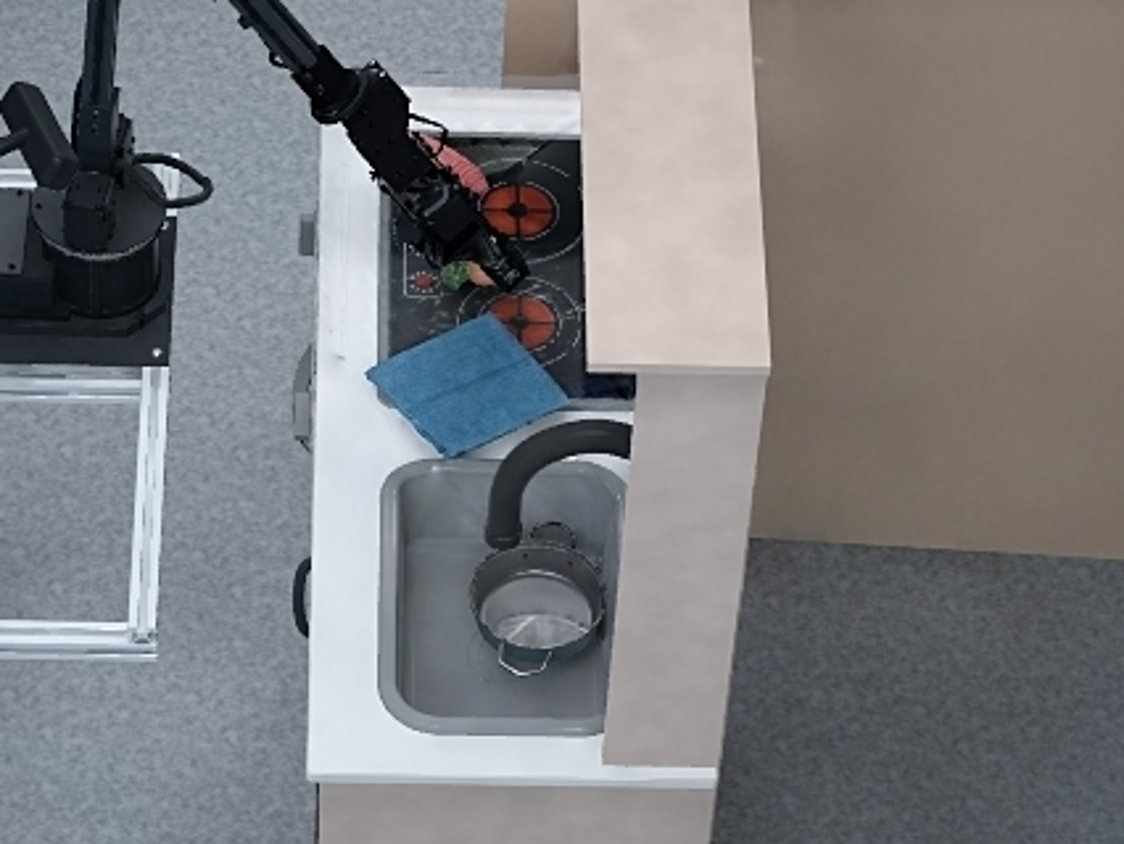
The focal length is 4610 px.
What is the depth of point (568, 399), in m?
3.369
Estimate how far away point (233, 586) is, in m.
4.124
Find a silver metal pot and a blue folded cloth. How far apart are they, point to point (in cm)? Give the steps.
Silver metal pot: pixel (563, 586), depth ~ 334.9 cm
Blue folded cloth: pixel (478, 373), depth ~ 338.2 cm
Offset in the image plane ~ 16.7 cm
Depth offset = 338.2 - 334.9 = 3.3 cm
Straight-line distance = sqrt(offset in the image plane**2 + depth offset**2) = sqrt(16.7**2 + 3.3**2) = 17.0 cm
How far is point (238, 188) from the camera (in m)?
4.441
